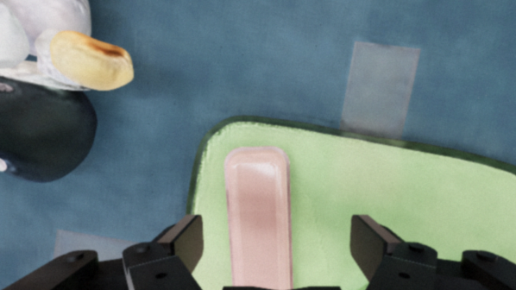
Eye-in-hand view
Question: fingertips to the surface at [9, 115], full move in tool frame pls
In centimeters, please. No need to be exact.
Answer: 15 cm left, then 6 cm up, then 3 cm forward.

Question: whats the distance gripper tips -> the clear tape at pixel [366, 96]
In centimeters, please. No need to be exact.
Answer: Roughly 14 cm.

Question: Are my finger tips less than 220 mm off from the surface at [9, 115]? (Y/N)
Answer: Y.

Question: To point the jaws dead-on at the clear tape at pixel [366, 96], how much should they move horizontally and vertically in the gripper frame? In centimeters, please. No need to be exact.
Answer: 7 cm right, then 8 cm up.

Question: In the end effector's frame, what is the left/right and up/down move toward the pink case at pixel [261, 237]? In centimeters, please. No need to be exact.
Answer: 1 cm left, then 3 cm down.

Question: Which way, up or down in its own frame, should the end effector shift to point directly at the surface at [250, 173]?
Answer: Up.

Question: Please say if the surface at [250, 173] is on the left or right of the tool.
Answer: Left.

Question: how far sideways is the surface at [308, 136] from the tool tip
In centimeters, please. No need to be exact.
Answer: 3 cm right.

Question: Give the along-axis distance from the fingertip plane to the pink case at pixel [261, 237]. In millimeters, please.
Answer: Roughly 57 mm.

